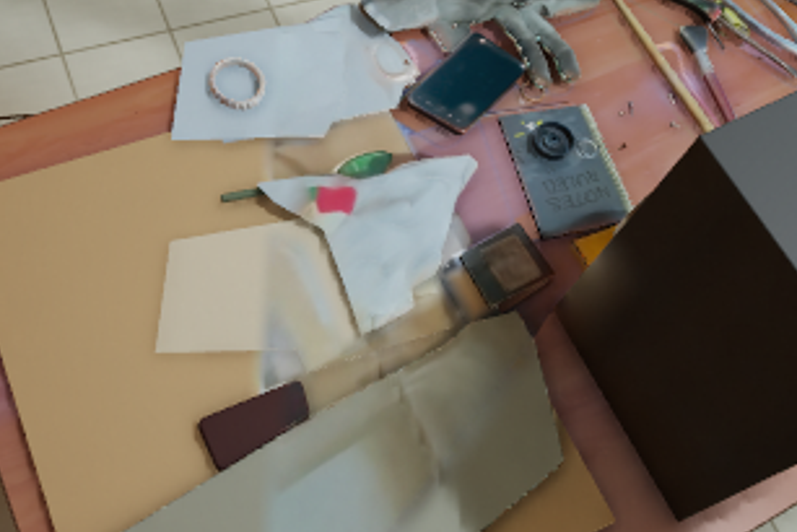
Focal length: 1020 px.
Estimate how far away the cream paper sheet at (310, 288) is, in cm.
89.5
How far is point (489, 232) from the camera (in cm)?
91.5
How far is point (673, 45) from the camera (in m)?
1.068
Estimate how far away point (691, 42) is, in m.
1.056
